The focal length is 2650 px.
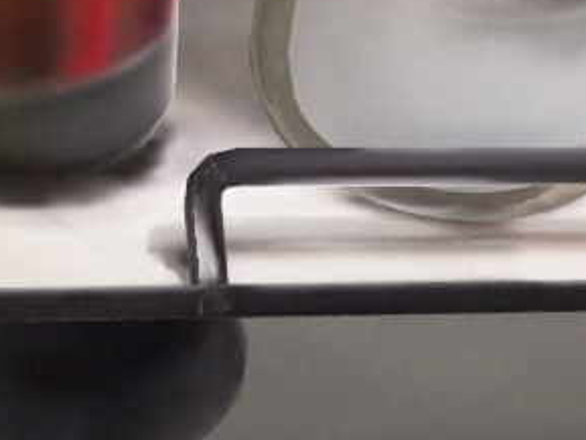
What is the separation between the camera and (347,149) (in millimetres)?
463

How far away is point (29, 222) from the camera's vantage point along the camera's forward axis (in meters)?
0.474

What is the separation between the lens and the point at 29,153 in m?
0.477

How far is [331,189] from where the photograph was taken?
0.492m

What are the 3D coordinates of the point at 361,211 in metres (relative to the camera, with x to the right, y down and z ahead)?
(0.013, -0.001, 0.488)

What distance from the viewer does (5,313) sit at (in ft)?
1.505

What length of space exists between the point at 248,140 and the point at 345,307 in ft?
0.150

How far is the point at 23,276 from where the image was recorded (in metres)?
0.462

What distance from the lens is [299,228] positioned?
48.2cm

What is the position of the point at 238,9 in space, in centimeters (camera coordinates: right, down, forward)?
(-1.1, -4.3, 53.4)

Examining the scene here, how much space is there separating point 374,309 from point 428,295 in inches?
0.40

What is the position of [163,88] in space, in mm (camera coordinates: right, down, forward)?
(-24, -24, 489)

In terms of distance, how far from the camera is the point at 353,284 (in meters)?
0.468

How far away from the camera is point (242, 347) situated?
52.9 cm

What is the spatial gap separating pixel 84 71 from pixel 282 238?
47 millimetres

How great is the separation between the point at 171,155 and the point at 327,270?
4.1 cm
